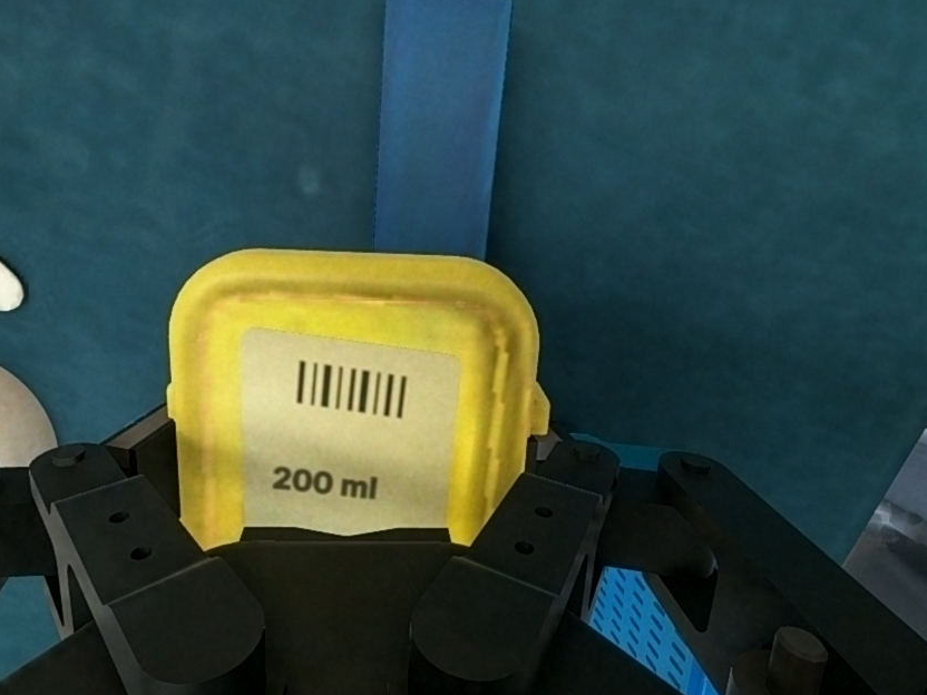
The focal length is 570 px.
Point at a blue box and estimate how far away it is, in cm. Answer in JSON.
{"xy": [449, 140], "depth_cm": 24.8}
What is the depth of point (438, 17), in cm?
23.7
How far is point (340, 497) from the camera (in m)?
0.119
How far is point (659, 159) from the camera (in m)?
0.280
